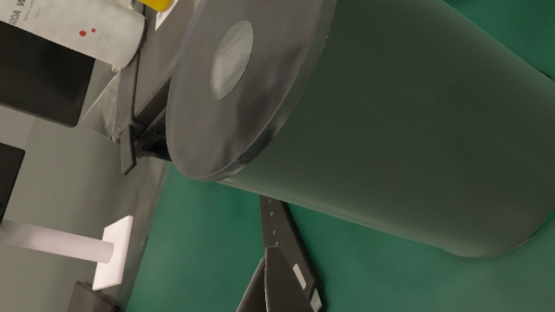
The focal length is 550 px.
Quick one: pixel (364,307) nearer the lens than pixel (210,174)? No.
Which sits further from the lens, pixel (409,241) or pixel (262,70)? Pixel (409,241).
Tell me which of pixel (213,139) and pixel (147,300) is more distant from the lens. Pixel (147,300).
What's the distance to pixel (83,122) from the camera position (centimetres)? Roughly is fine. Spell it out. One hundred five centimetres.
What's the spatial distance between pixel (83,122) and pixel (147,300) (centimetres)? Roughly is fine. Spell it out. Forty-eight centimetres.
